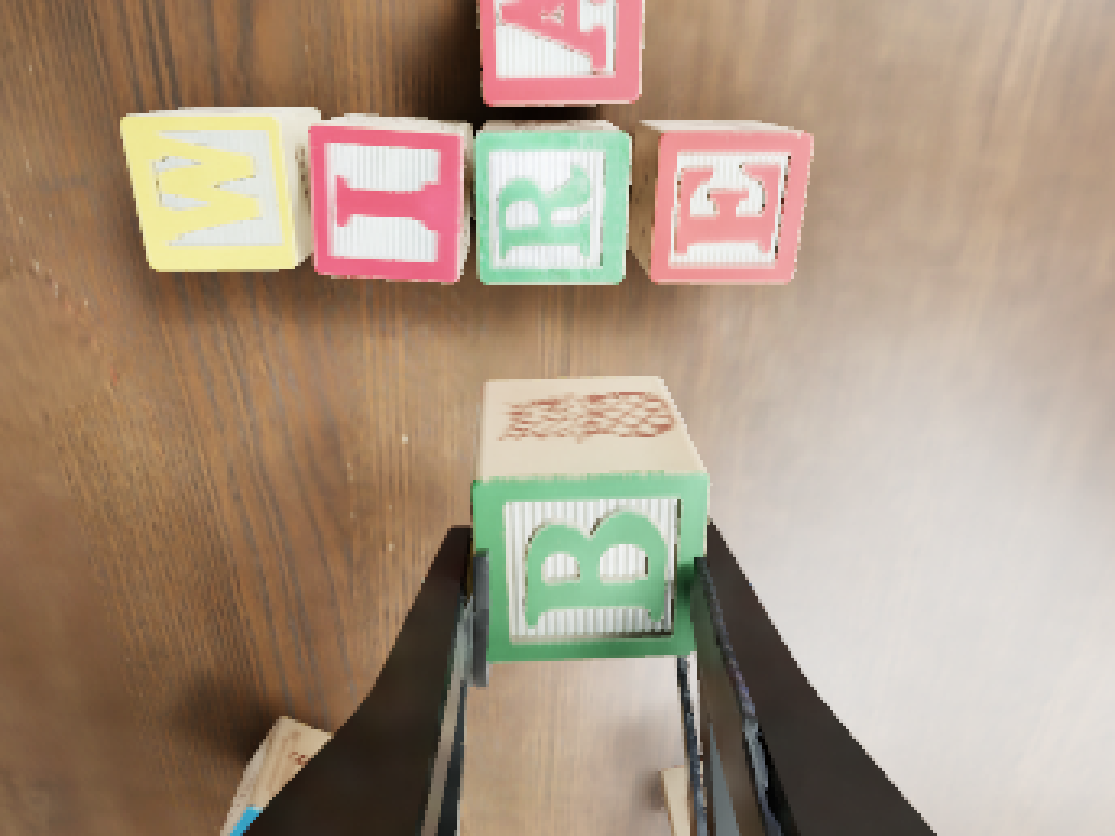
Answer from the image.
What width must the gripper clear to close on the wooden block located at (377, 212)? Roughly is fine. Just about 3 cm.
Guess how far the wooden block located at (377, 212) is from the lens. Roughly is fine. 14 cm or so.
